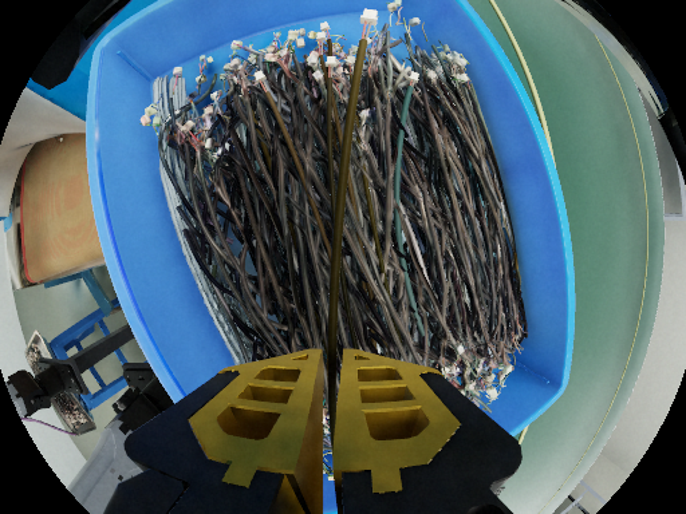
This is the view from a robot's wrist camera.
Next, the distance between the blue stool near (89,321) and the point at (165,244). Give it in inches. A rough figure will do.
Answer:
38
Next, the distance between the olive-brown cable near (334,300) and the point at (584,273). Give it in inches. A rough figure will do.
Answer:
15
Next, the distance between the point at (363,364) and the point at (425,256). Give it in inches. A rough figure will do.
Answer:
4
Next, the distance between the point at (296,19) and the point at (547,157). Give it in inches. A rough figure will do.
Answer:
9
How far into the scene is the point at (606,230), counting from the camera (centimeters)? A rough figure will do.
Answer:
24
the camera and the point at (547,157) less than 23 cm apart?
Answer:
Yes.
